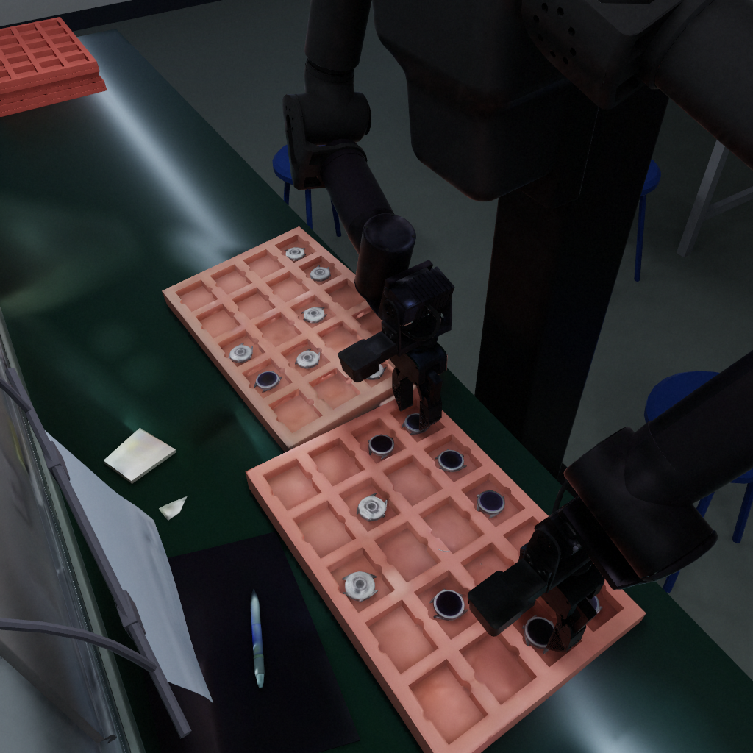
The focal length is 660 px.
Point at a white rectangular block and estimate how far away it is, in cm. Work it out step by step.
Pixel: (140, 457)
Endpoints: (119, 474), (158, 439)
Size in the image = √((158 - 119)² + (474 - 439)²) = 52 px
Real size ≈ 8.6 cm
Depth = focal length · real size / size in the image = 660 · 8.6 / 52 = 109.2 cm
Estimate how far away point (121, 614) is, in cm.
46.4
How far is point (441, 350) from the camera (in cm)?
99.4
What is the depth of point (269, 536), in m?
1.008
